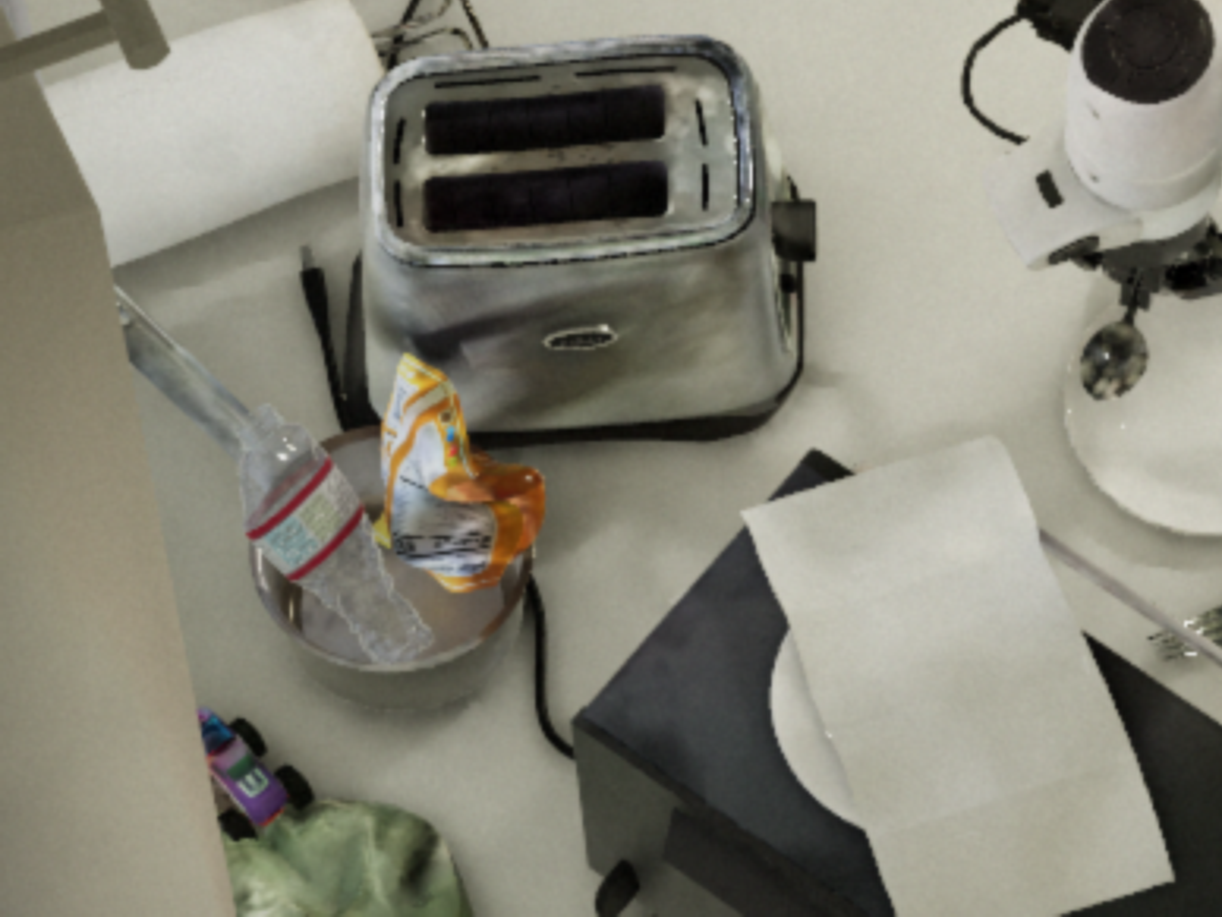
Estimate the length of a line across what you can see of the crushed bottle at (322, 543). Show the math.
Real span ≈ 6.0 cm
Opposite edges: (283, 573), (364, 512)
Span in the image = √((364 − 283)² + (573 − 512)²) = 101 px
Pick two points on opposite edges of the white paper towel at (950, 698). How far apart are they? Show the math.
Real span ≈ 14.6 cm
Opposite edges: (834, 743), (1088, 646)
Span in the image = √((1088 − 834)² + (743 − 646)²) = 272 px
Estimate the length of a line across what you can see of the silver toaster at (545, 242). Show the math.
Real span ≈ 27.0 cm
Opposite edges: (362, 242), (815, 242)
Span in the image = 815 − 362 = 453 px
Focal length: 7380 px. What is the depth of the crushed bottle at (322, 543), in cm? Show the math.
Depth = focal length × real span ÷ span in the image = 7380 × 6.0 ÷ 101 = 438.4 cm
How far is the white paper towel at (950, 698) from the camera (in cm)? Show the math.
Depth = focal length × real span ÷ span in the image = 7380 × 14.6 ÷ 272 = 396.1 cm
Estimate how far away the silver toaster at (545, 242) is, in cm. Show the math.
Depth = focal length × real span ÷ span in the image = 7380 × 27.0 ÷ 453 = 439.9 cm
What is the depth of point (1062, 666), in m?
3.931
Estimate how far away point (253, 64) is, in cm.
424.0
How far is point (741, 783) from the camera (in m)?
3.914
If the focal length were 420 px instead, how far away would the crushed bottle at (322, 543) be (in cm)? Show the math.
Depth = focal length × real span ÷ span in the image = 420 × 6.0 ÷ 101 = 25.0 cm
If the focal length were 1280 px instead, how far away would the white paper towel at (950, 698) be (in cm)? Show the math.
Depth = focal length × real span ÷ span in the image = 1280 × 14.6 ÷ 272 = 68.7 cm
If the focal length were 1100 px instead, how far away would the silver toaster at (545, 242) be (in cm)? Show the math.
Depth = focal length × real span ÷ span in the image = 1100 × 27.0 ÷ 453 = 65.6 cm
